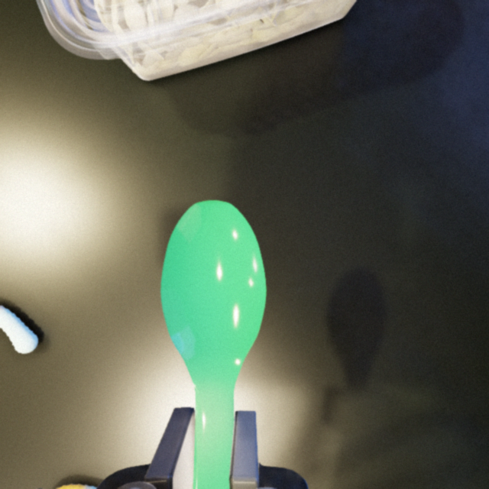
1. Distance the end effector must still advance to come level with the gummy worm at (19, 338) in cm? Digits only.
8.5
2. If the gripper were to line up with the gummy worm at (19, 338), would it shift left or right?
left
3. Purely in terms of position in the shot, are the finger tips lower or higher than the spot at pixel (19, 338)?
lower
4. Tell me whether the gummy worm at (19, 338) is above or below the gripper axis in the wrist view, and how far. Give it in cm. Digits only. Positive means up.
0.9
